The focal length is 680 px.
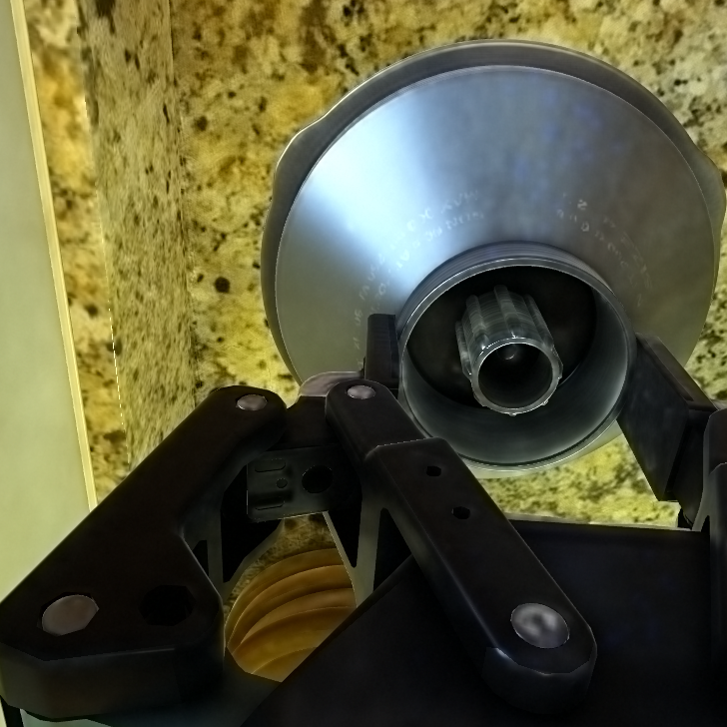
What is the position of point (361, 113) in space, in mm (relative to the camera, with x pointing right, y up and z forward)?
(-1, 69, 185)

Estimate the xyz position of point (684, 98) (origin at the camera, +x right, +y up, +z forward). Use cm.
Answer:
(15.6, 12.9, 32.4)

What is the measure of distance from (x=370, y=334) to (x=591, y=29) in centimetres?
24.7

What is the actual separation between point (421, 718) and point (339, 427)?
5.2 centimetres

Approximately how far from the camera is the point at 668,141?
172 millimetres

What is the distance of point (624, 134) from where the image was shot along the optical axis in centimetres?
16.6

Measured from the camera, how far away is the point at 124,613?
0.07 m

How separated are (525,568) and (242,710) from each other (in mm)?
34

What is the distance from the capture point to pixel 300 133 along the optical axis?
18.8cm

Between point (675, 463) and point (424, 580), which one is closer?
point (424, 580)

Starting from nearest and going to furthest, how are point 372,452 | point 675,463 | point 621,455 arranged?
point 372,452
point 675,463
point 621,455

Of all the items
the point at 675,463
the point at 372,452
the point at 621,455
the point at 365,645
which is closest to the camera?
the point at 365,645

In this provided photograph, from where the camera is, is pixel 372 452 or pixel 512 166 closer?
pixel 372 452

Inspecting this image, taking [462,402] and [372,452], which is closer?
[372,452]

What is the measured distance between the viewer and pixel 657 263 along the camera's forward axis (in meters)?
0.17

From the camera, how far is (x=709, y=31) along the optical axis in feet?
1.02

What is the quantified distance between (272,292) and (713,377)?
0.30 meters

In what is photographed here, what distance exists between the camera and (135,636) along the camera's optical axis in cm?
7.0

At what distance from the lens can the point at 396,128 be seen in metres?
0.17

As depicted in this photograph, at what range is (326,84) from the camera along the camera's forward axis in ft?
1.09

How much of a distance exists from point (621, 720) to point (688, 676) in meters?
0.01

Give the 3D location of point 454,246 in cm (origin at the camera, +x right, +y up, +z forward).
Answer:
(2.1, 2.7, 15.6)
